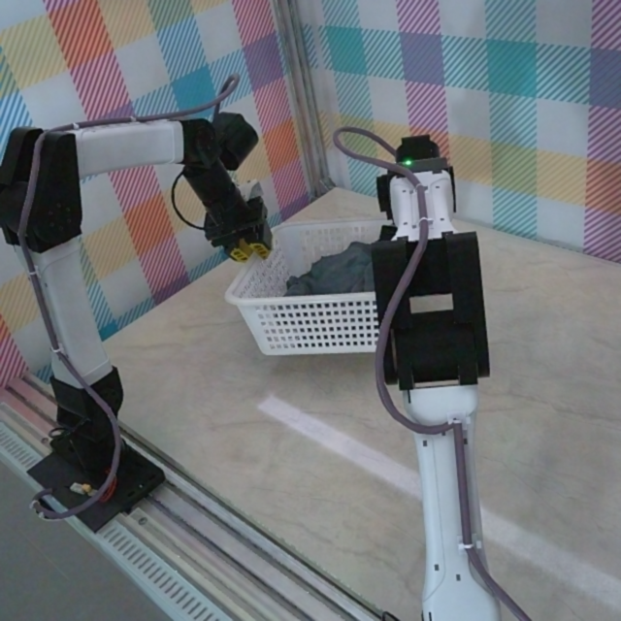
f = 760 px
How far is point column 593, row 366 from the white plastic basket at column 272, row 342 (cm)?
45 cm.
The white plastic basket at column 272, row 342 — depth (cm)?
109 cm.
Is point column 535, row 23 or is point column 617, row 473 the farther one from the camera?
Point column 535, row 23.
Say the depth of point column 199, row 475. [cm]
103 cm.
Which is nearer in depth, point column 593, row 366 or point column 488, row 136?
Point column 593, row 366.
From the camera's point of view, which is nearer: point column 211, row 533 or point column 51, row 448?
Point column 211, row 533.
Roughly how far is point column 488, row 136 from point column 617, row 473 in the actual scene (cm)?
64 cm.
